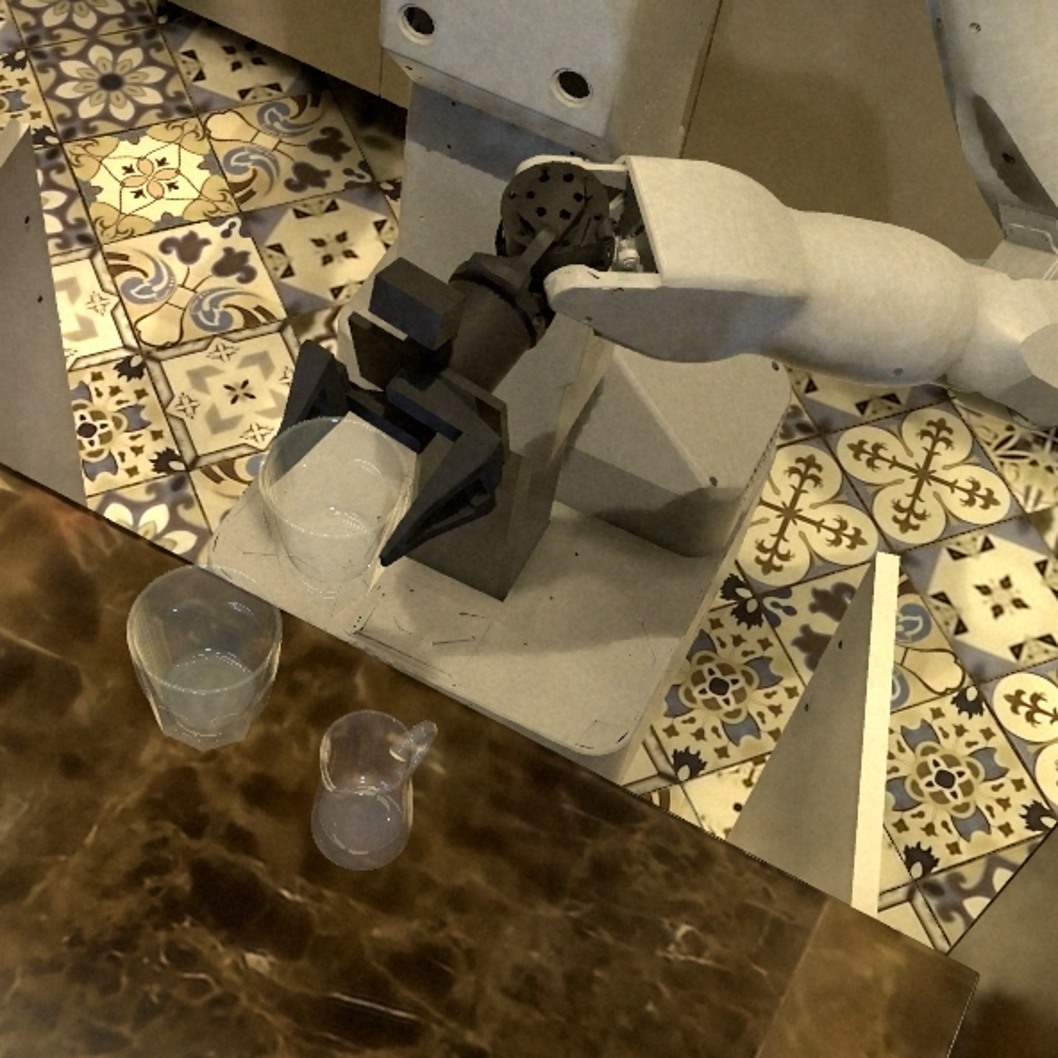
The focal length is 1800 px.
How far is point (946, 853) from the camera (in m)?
2.096
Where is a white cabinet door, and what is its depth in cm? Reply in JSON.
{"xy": [803, 810], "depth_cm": 146.5}
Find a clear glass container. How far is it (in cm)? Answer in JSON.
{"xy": [365, 828], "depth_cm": 91.4}
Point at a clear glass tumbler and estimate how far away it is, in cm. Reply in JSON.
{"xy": [356, 494], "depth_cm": 100.7}
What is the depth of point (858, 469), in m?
2.394
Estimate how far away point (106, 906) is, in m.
0.931
